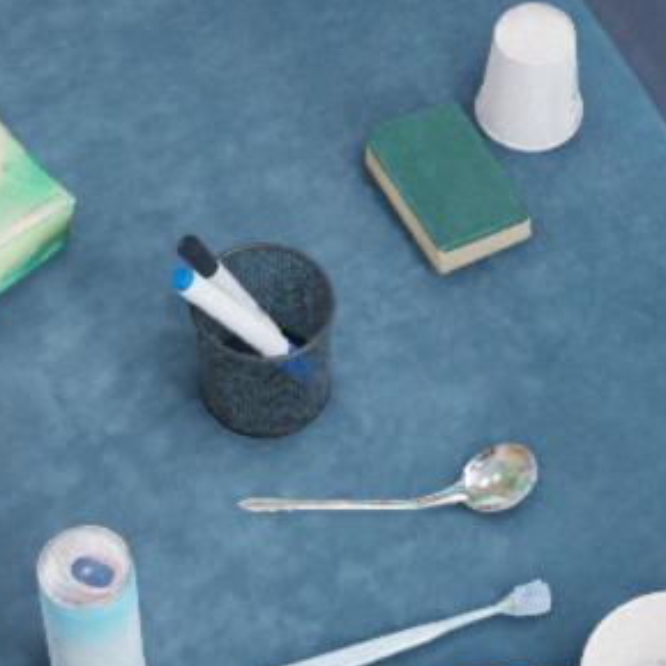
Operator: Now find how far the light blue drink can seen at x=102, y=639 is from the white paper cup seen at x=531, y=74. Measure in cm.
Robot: 50 centimetres
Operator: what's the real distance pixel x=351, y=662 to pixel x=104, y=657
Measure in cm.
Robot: 16 centimetres
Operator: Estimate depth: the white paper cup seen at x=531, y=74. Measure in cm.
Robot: 196 centimetres
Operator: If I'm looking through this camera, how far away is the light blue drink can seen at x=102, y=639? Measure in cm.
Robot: 171 centimetres
